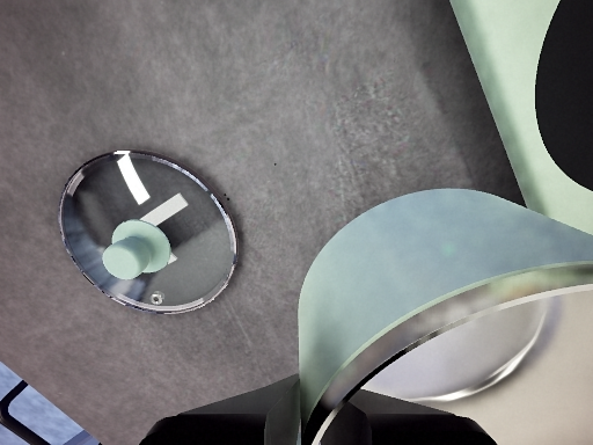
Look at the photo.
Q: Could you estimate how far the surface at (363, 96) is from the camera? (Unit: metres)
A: 0.207 meters.
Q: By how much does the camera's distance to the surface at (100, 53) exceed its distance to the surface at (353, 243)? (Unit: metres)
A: 0.072 meters.
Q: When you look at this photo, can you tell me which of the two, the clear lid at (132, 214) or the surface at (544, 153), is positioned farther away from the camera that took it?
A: The clear lid at (132, 214).
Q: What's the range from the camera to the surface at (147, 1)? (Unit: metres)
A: 0.191 meters.
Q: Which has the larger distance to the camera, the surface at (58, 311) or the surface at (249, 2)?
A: The surface at (58, 311).
